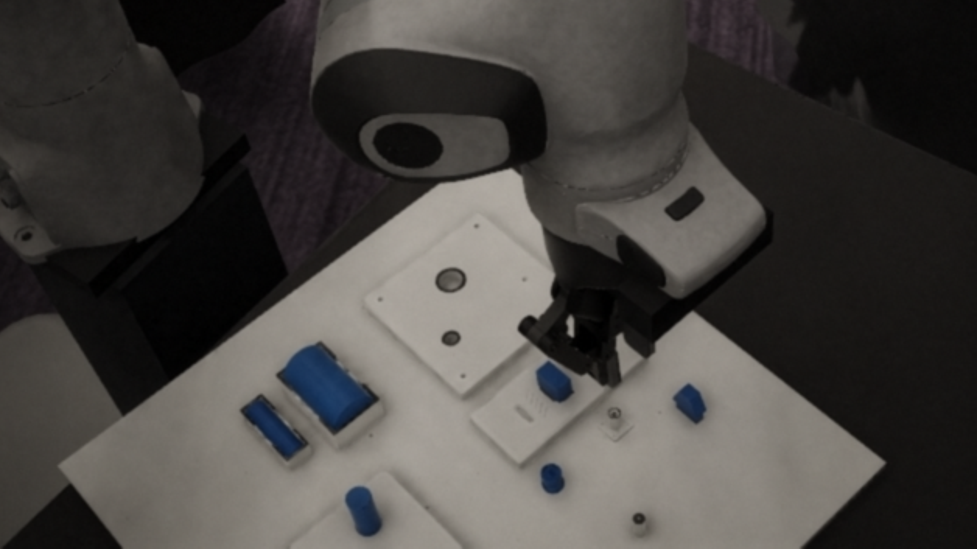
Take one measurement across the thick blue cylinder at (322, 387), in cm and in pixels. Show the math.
Actual span ~ 3.3 cm
Opposite edges: (307, 404), (342, 368)
Span in pixels = sqrt((342 - 307)**2 + (404 - 368)**2) = 50 px
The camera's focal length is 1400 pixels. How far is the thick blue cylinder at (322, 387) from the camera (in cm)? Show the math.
Depth = focal length * actual span / span in pixels = 1400 * 3.3 / 50 = 92.4 cm
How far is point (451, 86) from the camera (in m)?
0.624
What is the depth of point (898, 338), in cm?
94.7
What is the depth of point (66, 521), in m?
0.919
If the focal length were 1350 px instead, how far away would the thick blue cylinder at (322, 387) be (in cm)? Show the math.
Depth = focal length * actual span / span in pixels = 1350 * 3.3 / 50 = 89.1 cm
